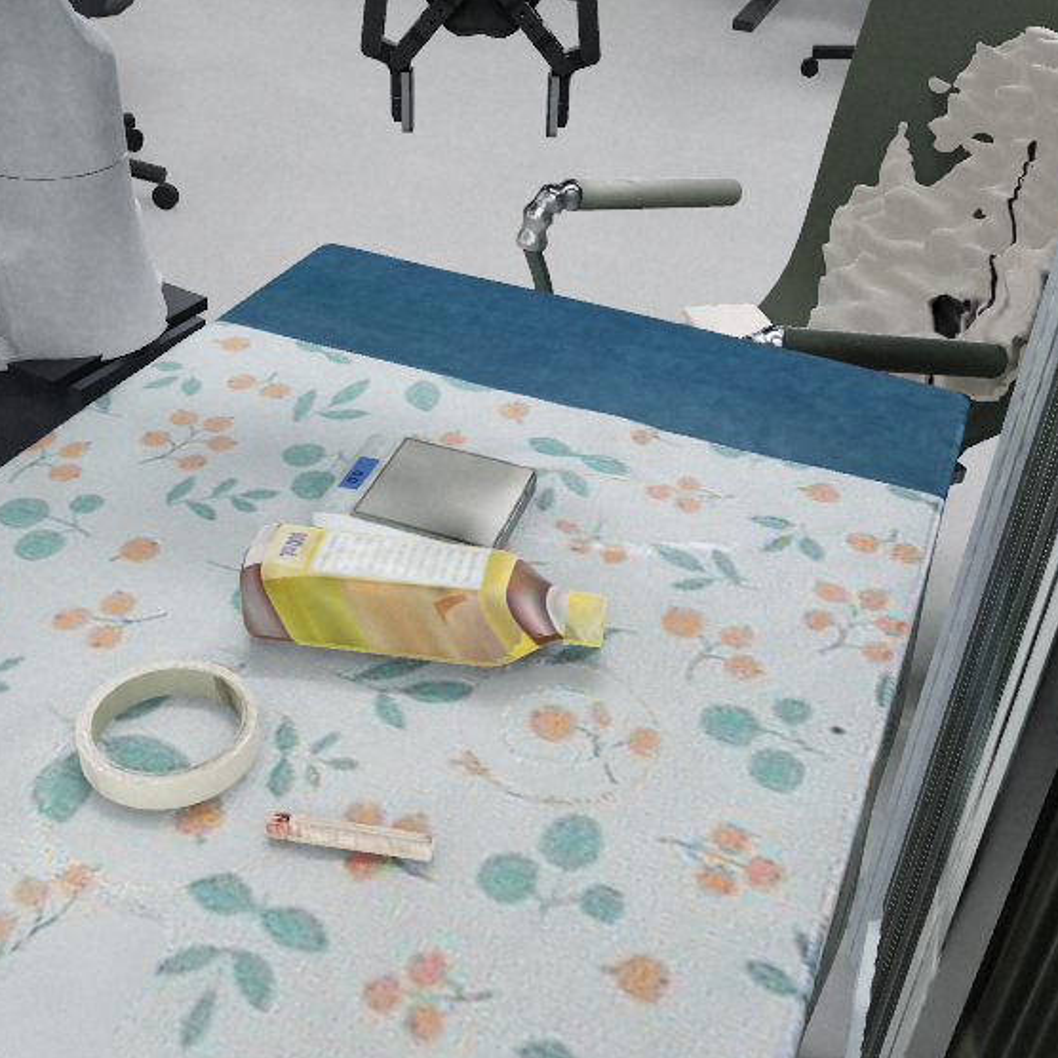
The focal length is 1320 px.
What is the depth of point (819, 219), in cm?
173.3
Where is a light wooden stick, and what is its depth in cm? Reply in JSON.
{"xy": [292, 832], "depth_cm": 65.2}
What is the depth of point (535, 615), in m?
0.75
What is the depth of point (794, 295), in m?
1.77
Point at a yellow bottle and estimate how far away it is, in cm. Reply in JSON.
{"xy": [364, 594], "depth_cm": 73.9}
